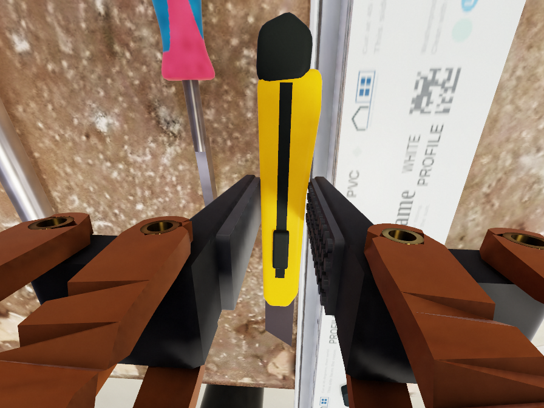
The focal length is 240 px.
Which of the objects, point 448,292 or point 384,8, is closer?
point 448,292

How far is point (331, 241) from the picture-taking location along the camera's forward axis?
0.165 feet

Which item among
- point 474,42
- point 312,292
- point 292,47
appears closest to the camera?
point 292,47

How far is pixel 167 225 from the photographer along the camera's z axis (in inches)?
1.63

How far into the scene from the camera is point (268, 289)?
0.391ft

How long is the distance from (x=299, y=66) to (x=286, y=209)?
0.180 ft

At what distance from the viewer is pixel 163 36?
12.8cm

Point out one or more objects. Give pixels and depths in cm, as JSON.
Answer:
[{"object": "yellow utility knife", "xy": [285, 51], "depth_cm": 8.8}]

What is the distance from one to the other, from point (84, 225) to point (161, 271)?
0.024 m

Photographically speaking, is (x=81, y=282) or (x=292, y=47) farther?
(x=292, y=47)

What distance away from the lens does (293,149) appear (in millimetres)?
98

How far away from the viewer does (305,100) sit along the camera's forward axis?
0.093m

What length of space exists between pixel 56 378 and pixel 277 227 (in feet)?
0.310

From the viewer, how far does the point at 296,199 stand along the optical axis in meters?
0.104

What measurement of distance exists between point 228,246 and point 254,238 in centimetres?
3.8

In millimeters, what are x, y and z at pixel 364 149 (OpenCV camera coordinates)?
(49, -27, 126)

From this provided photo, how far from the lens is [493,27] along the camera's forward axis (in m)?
0.107

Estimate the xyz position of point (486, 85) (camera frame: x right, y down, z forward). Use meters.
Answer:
(0.100, -0.053, 0.114)
